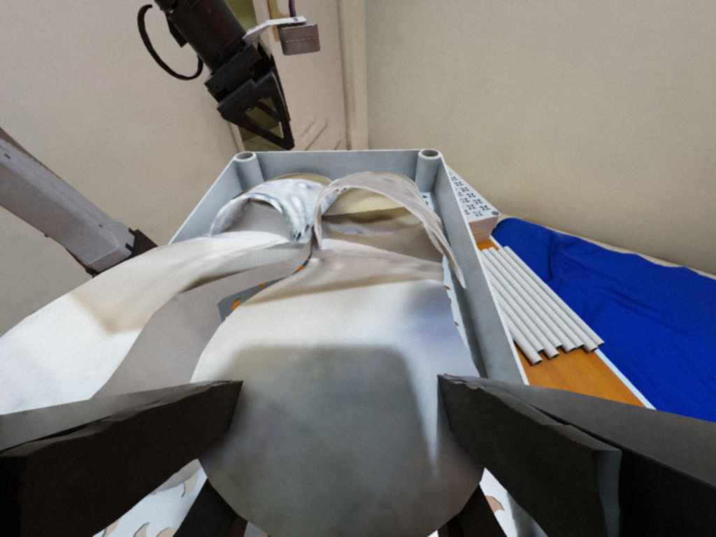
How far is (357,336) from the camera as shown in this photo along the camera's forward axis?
0.073m

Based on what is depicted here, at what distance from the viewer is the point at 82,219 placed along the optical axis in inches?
13.95

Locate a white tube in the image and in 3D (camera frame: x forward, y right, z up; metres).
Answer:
[500, 280], at (0.568, 0.280, -0.024)

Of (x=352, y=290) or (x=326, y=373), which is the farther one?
(x=352, y=290)

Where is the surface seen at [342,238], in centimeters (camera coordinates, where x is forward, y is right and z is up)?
(19.4, -1.1, 2.0)

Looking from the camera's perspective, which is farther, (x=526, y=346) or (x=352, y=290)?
(x=526, y=346)

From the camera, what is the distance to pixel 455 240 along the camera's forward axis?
210 millimetres

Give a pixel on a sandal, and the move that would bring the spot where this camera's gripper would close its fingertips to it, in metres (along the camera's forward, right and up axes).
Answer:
[322,432], offset (-0.032, -0.003, 0.005)

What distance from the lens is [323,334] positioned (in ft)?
0.240

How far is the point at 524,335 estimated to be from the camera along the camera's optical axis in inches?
19.05

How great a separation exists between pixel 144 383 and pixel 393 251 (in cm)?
13.3

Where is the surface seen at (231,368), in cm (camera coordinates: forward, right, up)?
(6.5, -2.8, -2.2)

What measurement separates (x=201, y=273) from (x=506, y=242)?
1.399 meters

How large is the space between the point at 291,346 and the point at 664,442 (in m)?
0.062

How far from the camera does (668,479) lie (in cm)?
2.0

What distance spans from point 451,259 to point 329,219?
93 mm

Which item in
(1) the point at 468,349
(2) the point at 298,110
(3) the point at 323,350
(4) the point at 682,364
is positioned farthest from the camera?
(2) the point at 298,110

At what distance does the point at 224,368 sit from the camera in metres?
0.065

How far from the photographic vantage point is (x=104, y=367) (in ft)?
0.267
